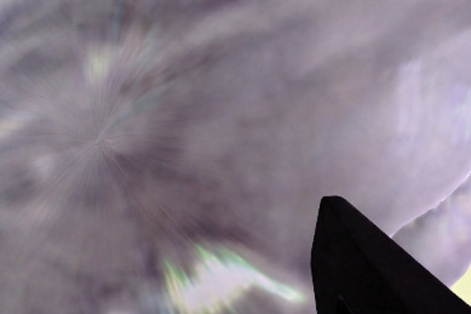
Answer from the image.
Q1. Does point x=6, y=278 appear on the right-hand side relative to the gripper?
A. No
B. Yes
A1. A. No

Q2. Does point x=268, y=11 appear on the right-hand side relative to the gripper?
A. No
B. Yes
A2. B. Yes

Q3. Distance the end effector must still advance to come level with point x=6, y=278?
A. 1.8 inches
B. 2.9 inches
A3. A. 1.8 inches

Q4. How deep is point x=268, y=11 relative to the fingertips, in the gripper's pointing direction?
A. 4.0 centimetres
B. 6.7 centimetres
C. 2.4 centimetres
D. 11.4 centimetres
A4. A. 4.0 centimetres

